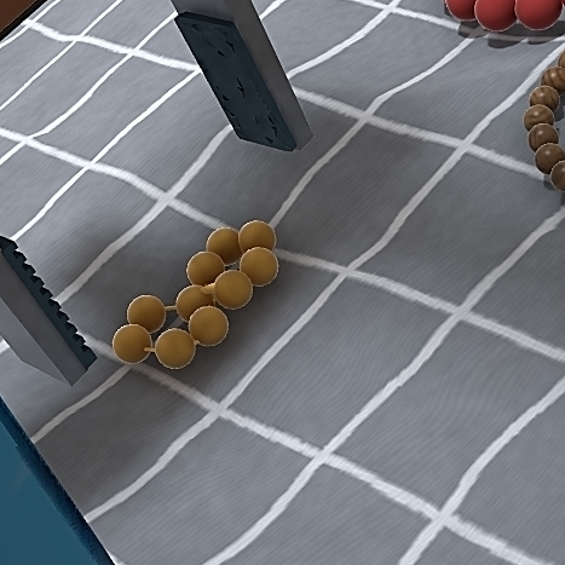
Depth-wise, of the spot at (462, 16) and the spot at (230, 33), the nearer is the spot at (230, 33).
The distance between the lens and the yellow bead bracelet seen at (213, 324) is 14.1 inches.
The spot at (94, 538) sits 9.1 inches from the camera.
